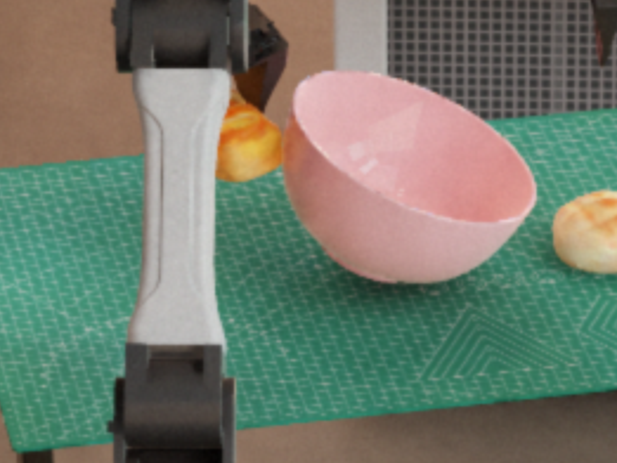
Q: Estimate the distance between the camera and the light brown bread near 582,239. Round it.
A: 4.4m
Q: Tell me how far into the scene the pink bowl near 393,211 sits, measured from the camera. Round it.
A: 4.3m
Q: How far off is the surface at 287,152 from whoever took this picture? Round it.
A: 4.4m
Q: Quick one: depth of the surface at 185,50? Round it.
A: 4.0m
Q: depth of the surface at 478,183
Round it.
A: 4.5m
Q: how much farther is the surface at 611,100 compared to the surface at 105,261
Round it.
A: 1.1m
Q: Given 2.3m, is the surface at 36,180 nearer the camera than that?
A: no
